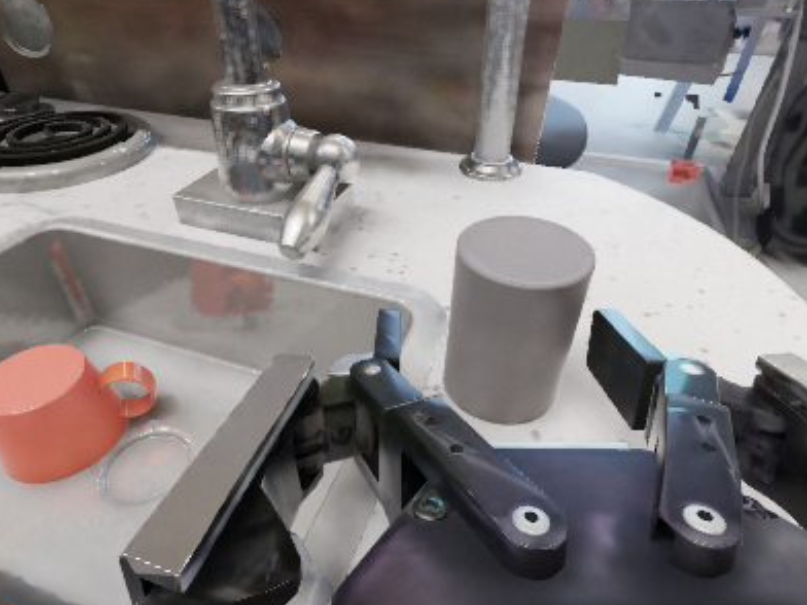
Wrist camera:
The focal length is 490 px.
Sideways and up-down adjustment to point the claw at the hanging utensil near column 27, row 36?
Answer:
Left 31.5 centimeters; up 11.1 centimeters
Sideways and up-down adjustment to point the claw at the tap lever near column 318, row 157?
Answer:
Left 7.4 centimeters; up 4.3 centimeters
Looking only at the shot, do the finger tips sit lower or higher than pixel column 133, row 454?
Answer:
Higher
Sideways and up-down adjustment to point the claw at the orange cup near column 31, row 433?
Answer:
Left 19.3 centimeters; down 6.4 centimeters
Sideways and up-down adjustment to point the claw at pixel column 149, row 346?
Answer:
Left 18.6 centimeters; down 7.1 centimeters
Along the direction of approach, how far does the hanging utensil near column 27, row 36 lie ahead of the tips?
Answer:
~26.6 centimeters
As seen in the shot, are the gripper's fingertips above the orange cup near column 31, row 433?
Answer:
Yes
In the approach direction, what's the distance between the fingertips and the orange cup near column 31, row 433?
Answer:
~2.0 centimeters
